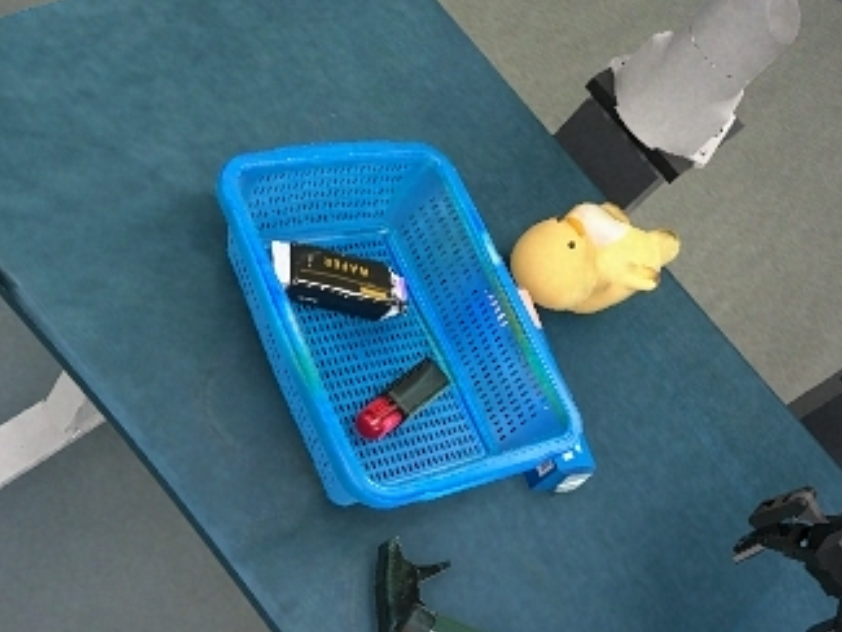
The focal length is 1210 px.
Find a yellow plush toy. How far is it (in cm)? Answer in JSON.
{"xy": [560, 278], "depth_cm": 124.1}
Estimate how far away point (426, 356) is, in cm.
120.5
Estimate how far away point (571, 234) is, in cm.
124.8
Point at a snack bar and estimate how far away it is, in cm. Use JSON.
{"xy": [343, 291], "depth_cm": 113.8}
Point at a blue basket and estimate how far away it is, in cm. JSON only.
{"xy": [239, 177], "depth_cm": 106.6}
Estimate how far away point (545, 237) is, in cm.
124.8
